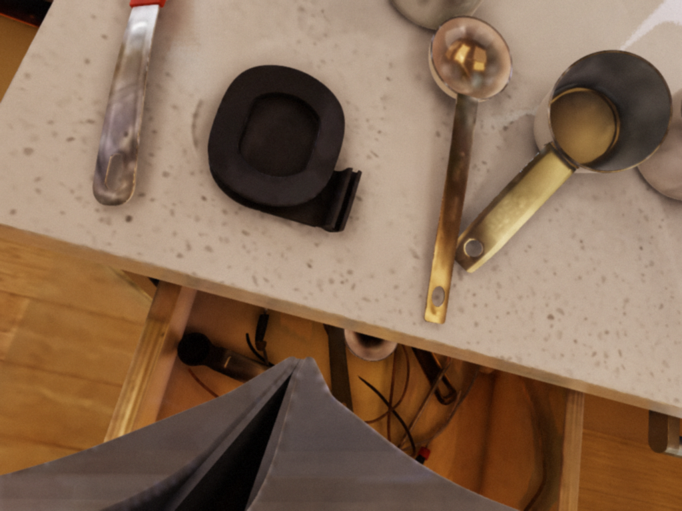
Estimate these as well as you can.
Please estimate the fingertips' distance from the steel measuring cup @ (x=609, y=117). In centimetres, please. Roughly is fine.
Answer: Approx. 22 cm
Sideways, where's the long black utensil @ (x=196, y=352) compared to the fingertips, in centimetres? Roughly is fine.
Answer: 9 cm to the left
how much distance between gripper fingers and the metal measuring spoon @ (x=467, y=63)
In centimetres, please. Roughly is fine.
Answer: Approx. 20 cm
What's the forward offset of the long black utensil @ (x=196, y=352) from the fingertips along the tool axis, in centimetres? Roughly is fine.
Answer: Approx. 14 cm
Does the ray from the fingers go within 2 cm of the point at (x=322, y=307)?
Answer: No
